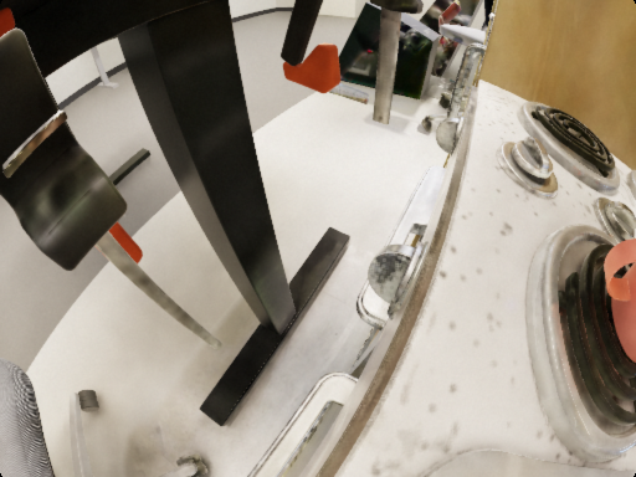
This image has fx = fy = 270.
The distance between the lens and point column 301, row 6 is 20.5 cm.
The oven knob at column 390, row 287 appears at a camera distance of 16.6 cm.
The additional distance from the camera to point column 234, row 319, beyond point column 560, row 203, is 53.4 cm.
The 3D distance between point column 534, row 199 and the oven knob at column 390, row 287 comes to 11.1 cm.
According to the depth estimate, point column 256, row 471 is 15.0 cm from the camera.
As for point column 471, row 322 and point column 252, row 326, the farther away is point column 252, row 326.
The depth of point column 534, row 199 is 13.2 cm.
